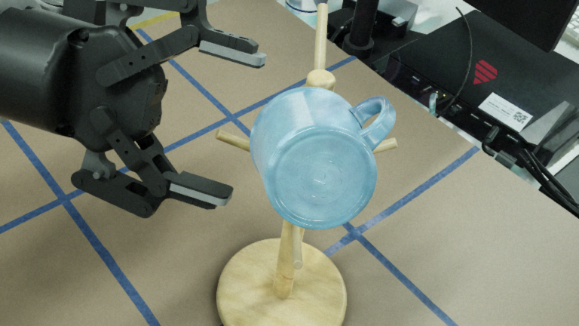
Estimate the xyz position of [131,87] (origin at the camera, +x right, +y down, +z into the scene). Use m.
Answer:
(-0.098, -0.047, 0.353)

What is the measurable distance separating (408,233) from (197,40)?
16.26 inches

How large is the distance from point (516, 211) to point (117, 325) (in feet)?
1.586

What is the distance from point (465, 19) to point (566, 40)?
248 mm

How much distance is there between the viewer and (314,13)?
3.400 feet

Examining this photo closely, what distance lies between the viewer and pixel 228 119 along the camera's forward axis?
0.766m

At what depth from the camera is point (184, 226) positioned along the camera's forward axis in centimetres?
64.3

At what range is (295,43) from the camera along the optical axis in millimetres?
898

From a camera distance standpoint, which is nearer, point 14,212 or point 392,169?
point 14,212

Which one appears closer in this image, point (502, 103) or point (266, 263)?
point (266, 263)

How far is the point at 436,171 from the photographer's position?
29.09 inches

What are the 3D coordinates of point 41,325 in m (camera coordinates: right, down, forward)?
(-0.239, 0.157, 0.548)

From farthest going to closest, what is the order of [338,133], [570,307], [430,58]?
[430,58], [570,307], [338,133]

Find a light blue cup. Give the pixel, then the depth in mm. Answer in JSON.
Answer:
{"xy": [291, 140], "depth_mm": 311}

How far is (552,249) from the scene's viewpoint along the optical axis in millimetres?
671

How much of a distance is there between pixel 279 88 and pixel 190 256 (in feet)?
1.002

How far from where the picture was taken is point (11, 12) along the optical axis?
347 mm

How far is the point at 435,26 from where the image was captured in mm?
1122
